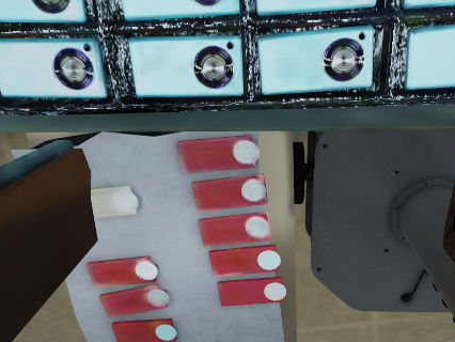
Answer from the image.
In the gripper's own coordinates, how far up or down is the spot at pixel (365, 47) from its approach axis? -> 0.024m up in the wrist view.
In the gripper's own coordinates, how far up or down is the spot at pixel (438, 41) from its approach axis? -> 0.030m up in the wrist view.
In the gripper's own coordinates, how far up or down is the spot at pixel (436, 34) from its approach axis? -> 0.035m up in the wrist view.
